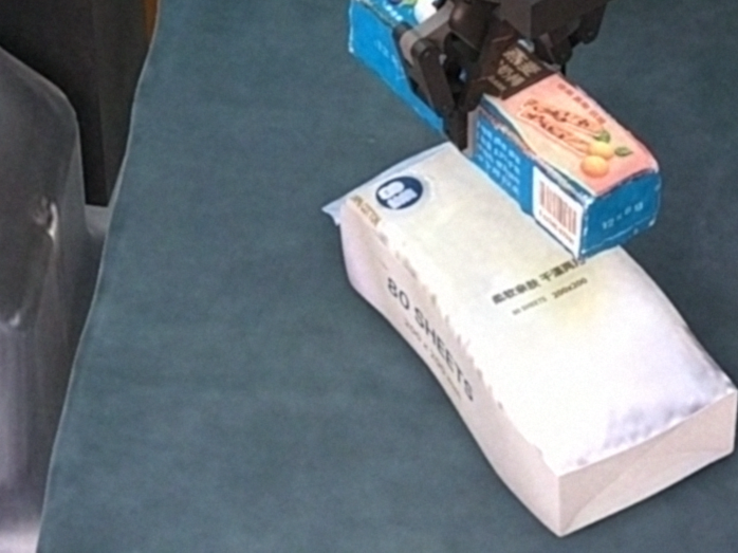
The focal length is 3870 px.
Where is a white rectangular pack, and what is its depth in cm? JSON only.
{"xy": [610, 421], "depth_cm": 206.4}
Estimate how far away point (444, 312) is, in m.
2.108
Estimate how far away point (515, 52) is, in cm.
212.3
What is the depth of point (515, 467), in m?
2.085
